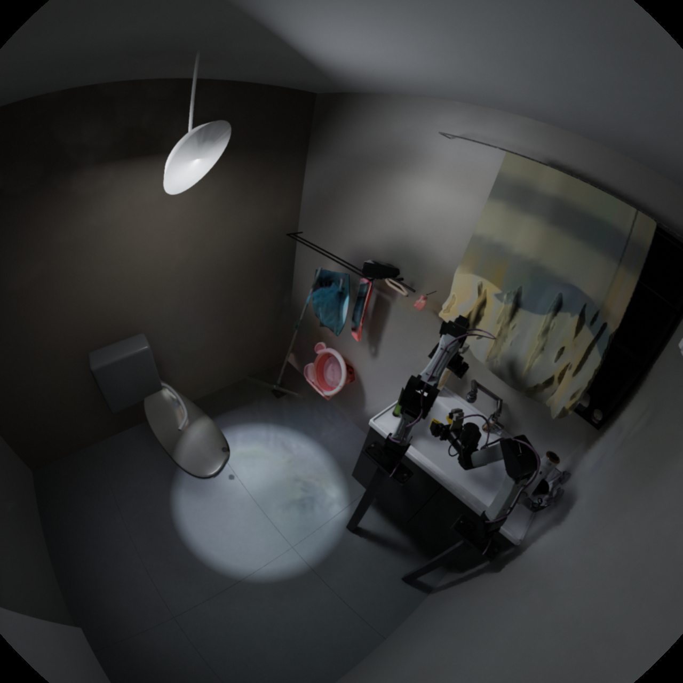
Q: how far the pink basin at x=328, y=377 from the grey tap at x=469, y=398
Use feet. Reply in plain English.
A: I'd say 3.5 feet.
Q: how far the blue towel at x=326, y=287 from the black bag at x=383, y=268
Use feet. Reply in plain English.
A: I'd say 1.3 feet.
Q: how far the mop at x=295, y=325 from the point at x=390, y=531
Use feet. Reply in plain English.
A: I'd say 4.7 feet.
Q: how far the point at x=387, y=134 from the point at x=359, y=466
Use feet. Reply in plain English.
A: I'd say 5.4 feet.
